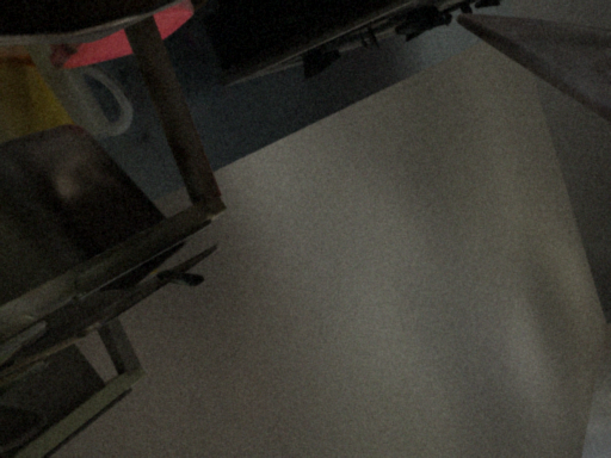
Camera distance of the steel rack at (150, 62)?
Answer: approximately 37.5 cm
Work out how far the spot at (520, 26) is from the camera's viewpoint.
Answer: approximately 31.0 cm
camera to the spot at (131, 350) distance pls
Answer: approximately 51.8 cm
Is it the case that the spot at (59, 181) is closer to the camera than the spot at (78, 376)?
Answer: yes
What's the distance from my viewpoint to the spot at (43, 87)?
Answer: approximately 53.3 cm
How far is the spot at (55, 397) from me, looking through this camera?
Answer: approximately 48.0 cm
Does the spot at (86, 332) lie beyond 20 cm of the camera?
Answer: yes
